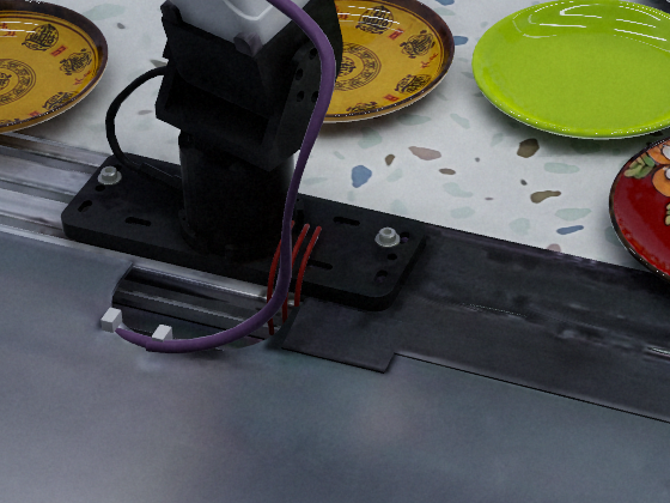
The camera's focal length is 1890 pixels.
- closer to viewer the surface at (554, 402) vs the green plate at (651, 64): surface at (554, 402)
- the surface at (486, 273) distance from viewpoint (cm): 103
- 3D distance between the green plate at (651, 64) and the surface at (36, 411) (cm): 46
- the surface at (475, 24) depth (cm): 123
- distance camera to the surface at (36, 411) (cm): 96
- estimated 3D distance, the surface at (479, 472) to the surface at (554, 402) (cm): 6
